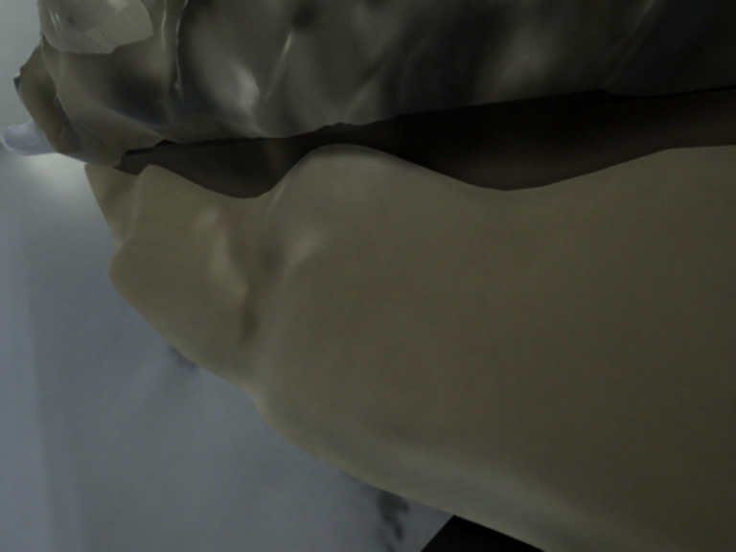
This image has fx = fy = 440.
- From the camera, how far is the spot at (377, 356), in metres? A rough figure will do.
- Approx. 0.12 m
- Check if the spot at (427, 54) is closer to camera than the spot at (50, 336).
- Yes
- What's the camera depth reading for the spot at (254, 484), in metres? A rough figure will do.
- Approx. 0.60 m
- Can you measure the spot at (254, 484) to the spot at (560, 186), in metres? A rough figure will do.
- Approx. 0.61 m
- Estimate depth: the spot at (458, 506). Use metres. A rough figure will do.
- Approx. 0.10 m
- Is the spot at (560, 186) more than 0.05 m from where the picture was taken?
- Yes
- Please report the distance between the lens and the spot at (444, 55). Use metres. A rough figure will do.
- Approx. 0.13 m
